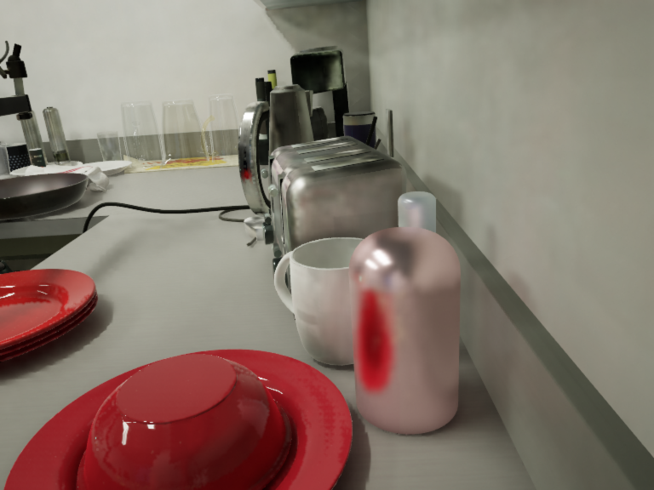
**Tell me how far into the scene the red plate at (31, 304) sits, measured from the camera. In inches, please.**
About 27.3 inches from the camera.

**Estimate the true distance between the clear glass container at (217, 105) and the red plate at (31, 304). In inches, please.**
My estimate is 45.4 inches.

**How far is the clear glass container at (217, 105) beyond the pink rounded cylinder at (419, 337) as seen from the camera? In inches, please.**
Depth difference is 51.8 inches.

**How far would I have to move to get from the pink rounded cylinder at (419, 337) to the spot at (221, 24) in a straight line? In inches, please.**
66.5 inches

